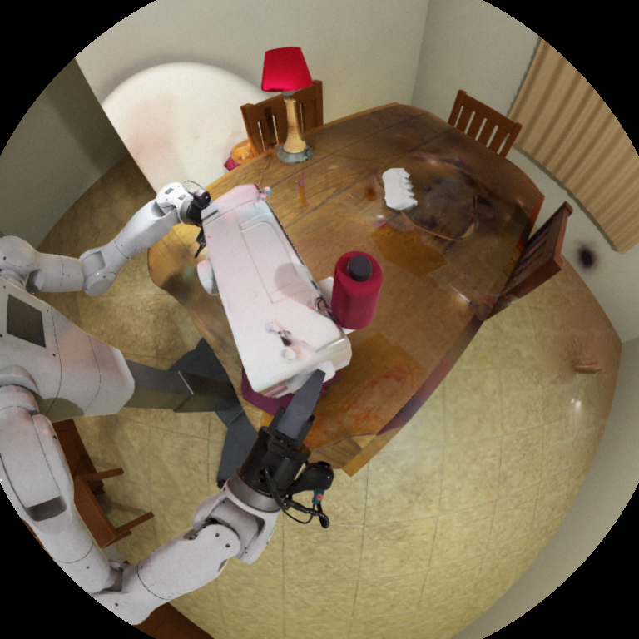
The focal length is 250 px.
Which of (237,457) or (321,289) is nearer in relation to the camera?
(321,289)

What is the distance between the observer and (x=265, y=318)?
286mm

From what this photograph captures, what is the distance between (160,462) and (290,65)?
2.07 m

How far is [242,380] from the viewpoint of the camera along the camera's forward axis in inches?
22.58

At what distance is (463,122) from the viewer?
3.223 feet

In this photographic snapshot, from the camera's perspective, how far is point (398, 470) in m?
1.19

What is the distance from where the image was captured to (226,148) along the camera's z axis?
1.23m

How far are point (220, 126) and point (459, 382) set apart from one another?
2.15 meters

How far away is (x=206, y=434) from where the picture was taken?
1.27 metres

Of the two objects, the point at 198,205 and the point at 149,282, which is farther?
the point at 149,282

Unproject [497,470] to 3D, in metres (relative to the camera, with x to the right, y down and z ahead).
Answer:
(1.183, 1.006, 1.128)

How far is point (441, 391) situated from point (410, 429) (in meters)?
0.30

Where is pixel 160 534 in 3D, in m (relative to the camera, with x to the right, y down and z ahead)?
(-1.103, 1.497, 0.994)

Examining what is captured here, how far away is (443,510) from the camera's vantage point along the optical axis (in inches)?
42.24

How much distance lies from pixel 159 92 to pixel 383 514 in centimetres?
257.2

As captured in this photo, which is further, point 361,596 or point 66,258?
point 361,596

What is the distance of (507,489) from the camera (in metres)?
1.07
